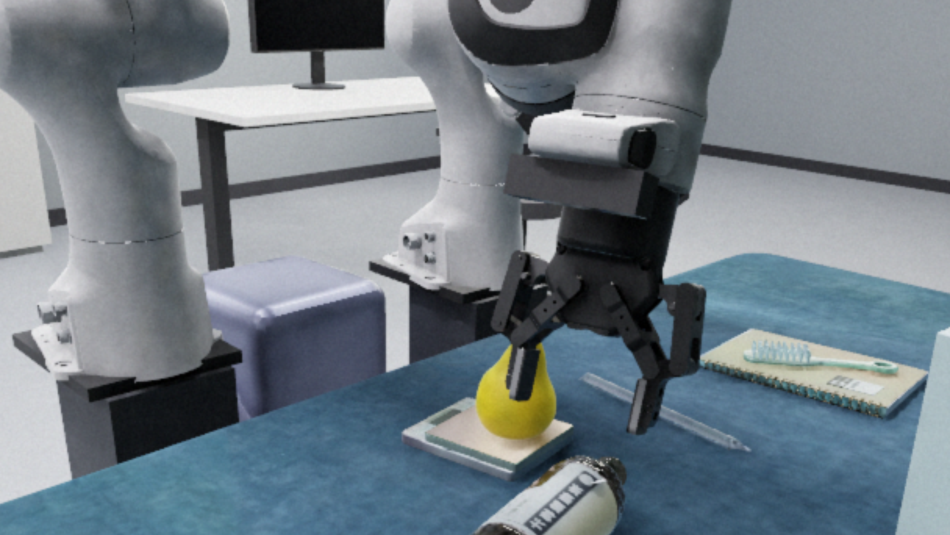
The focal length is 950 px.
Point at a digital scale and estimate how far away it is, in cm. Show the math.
Location: (450, 426)
Endpoints: (420, 422), (551, 455)
Apparent size = √((551 − 420)² + (455 − 422)²) = 135 px
Actual size ≈ 12.9 cm
Depth = focal length × actual size / apparent size = 950 × 12.9 / 135 = 90.8 cm
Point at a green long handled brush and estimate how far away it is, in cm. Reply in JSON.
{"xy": [803, 357], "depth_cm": 106.0}
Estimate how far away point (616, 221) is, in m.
0.600
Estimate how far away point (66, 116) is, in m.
0.853
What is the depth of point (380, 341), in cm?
125.2
